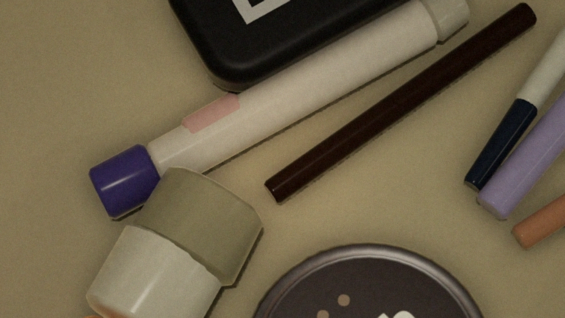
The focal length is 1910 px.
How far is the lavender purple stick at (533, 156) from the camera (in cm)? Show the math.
Actual size ~ 1.1 cm
Edge pixels: (518, 144), (548, 168)
Size in the image = sqrt((548 - 518)**2 + (168 - 144)**2) = 38 px
Distance = focal length * actual size / size in the image = 1910 * 1.1 / 38 = 55.3 cm
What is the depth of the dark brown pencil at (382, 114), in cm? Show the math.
Actual size ~ 9.5 cm
Edge pixels: (269, 194), (532, 10)
Size in the image = sqrt((532 - 269)**2 + (194 - 10)**2) = 321 px
Distance = focal length * actual size / size in the image = 1910 * 9.5 / 321 = 56.5 cm
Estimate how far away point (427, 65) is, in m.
0.565
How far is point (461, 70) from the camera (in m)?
0.557
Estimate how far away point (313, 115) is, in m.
0.562
